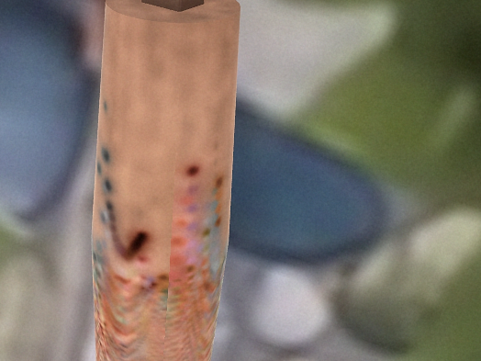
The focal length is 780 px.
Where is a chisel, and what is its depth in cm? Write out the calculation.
Location: (180, 286)
Opposite edges: (95, 159), (232, 166)
Span in pixels = √((232 - 95)² + (166 - 159)²) = 137 px
Physical span ≈ 2.4 cm
Depth = focal length × physical span / span in pixels = 780 × 2.4 / 137 = 13.7 cm
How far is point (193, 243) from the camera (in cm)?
13.5
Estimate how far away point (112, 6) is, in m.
0.124
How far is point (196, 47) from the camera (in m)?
0.120
